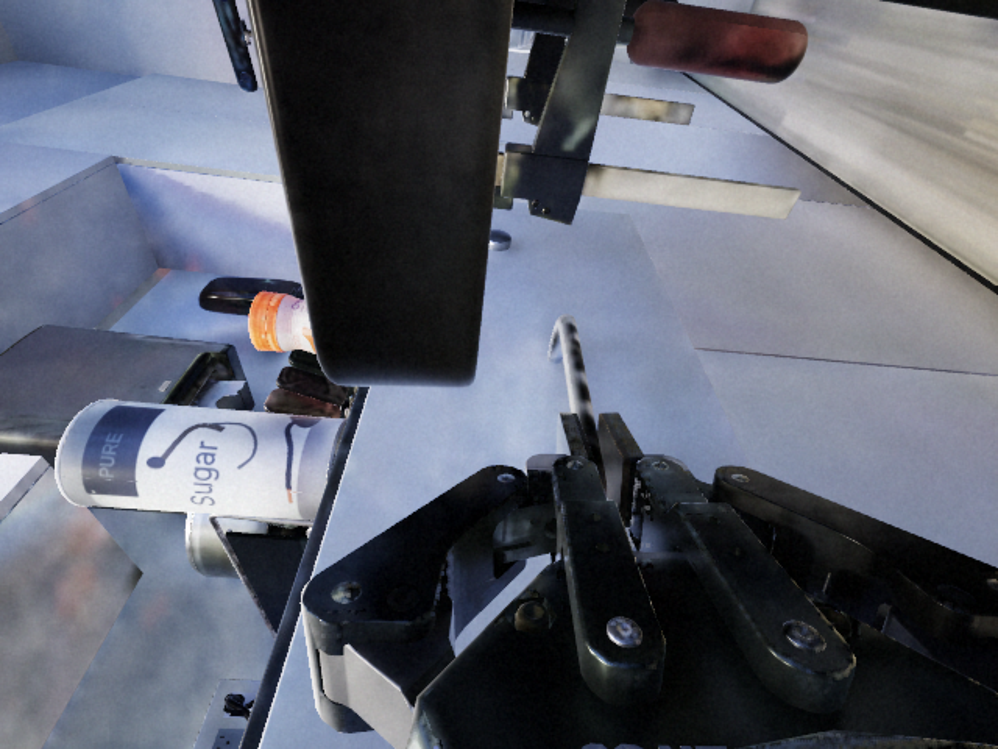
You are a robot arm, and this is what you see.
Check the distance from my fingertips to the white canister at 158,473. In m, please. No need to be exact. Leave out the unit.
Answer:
0.30
